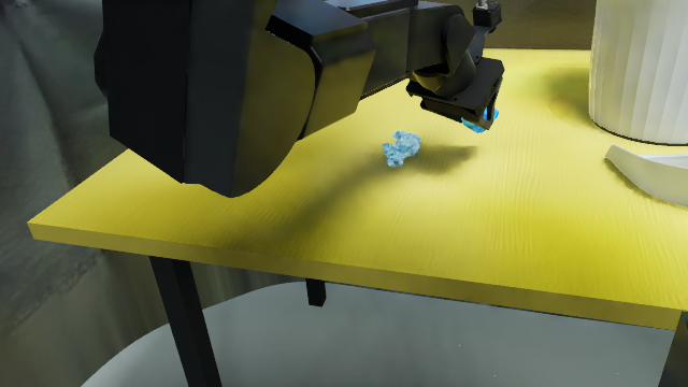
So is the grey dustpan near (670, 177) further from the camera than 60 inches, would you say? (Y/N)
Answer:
N
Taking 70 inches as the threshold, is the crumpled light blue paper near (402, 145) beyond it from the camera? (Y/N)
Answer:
N
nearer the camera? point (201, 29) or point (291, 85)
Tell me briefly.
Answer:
Point (201, 29), it seems.
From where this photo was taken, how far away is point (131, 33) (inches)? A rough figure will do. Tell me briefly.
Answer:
I'd say 11 inches.
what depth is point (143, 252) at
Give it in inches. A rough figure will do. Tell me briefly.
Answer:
Roughly 26 inches from the viewpoint.
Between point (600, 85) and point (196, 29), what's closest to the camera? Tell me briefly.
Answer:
Point (196, 29) is in front.
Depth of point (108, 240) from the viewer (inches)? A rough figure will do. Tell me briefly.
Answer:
Close to 26 inches.
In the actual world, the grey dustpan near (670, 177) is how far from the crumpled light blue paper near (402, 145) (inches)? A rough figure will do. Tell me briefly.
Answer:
Looks like 13 inches.
